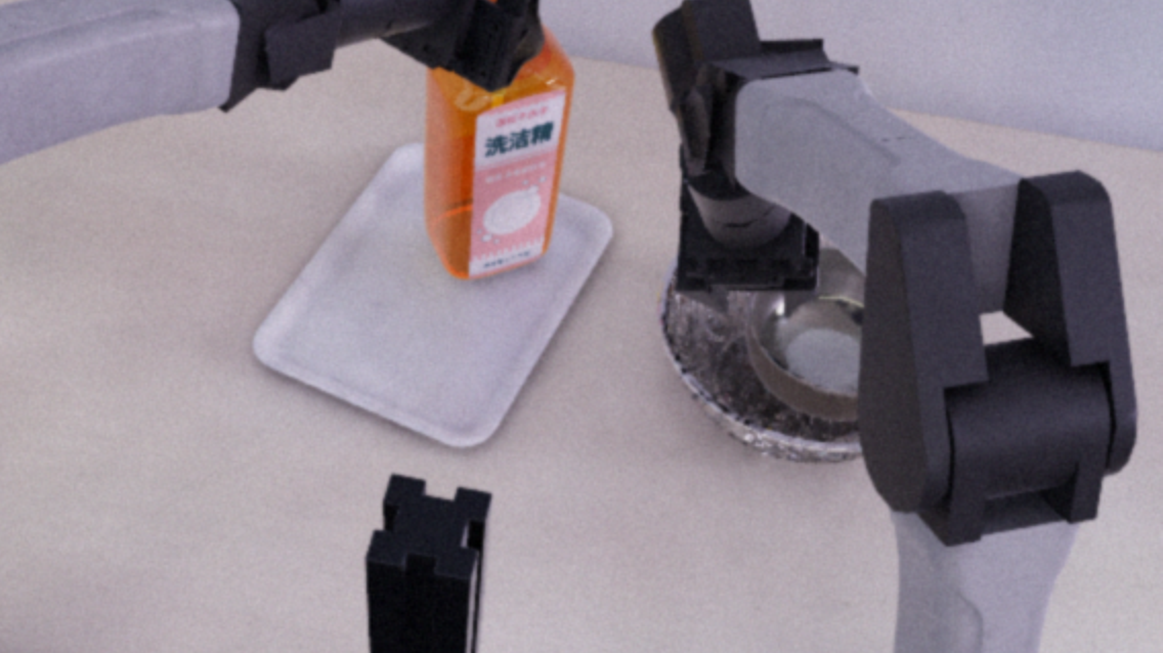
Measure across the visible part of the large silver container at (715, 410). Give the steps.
Real size ≈ 15.9 cm
Edge pixels: (657, 303), (826, 464)
Apparent size = √((826 - 657)² + (464 - 303)²) = 233 px
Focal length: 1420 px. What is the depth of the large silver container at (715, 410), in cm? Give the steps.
Depth = focal length × real size / apparent size = 1420 × 15.9 / 233 = 96.9 cm
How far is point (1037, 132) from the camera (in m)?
1.218
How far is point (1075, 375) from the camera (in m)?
0.557
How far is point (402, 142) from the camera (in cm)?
117.6
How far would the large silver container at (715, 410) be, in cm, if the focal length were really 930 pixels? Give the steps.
Depth = focal length × real size / apparent size = 930 × 15.9 / 233 = 63.5 cm
